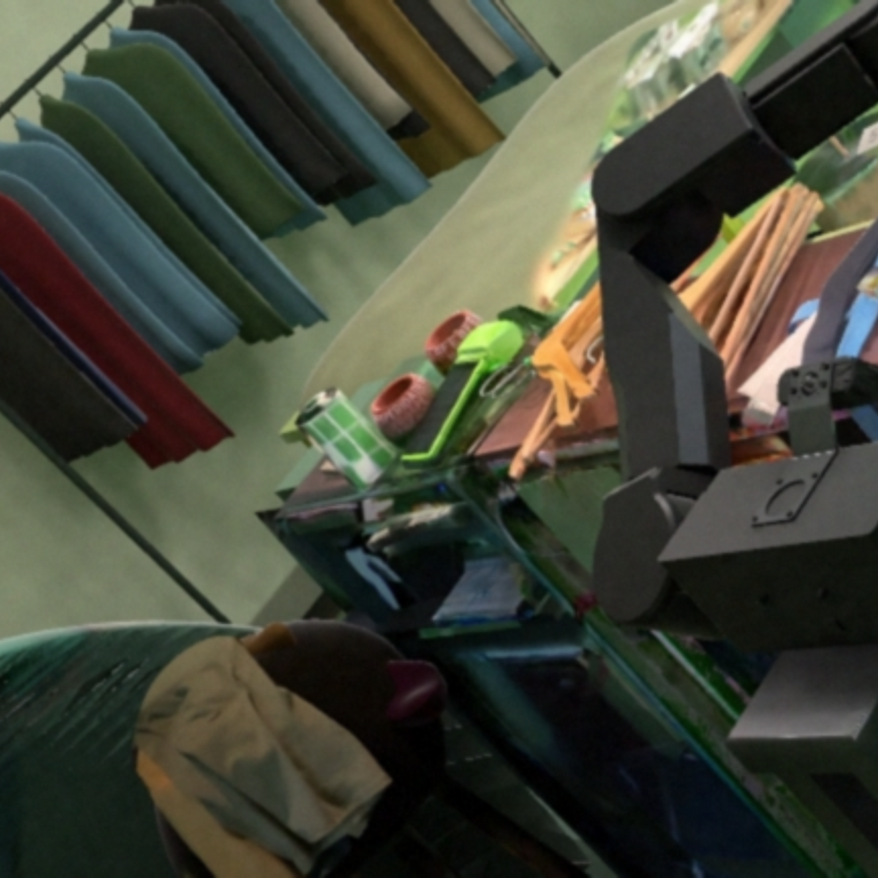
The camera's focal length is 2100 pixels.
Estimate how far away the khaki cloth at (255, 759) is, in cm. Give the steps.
Actual size ≈ 26.6 cm
Endpoints: (185, 843), (305, 701)
Apparent size = √((305 - 185)² + (843 - 701)²) = 186 px
Depth = focal length × actual size / apparent size = 2100 × 26.6 / 186 = 300.3 cm
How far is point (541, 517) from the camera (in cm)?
276.9
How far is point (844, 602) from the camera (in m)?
1.642
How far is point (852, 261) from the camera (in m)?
2.327
